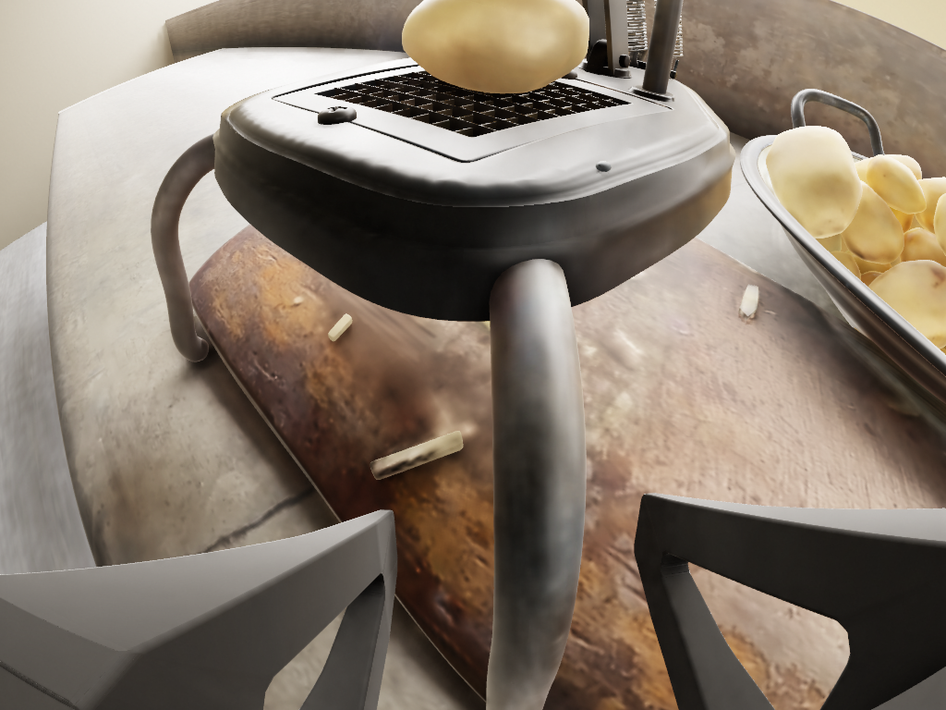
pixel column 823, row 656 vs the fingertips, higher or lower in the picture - Lower
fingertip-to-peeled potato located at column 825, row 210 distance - 33.9 cm
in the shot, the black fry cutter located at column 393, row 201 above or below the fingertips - Above
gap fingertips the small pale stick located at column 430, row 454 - 11.1 cm
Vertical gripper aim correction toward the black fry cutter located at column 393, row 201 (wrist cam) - Up
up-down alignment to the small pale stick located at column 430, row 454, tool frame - Down 2.5 cm
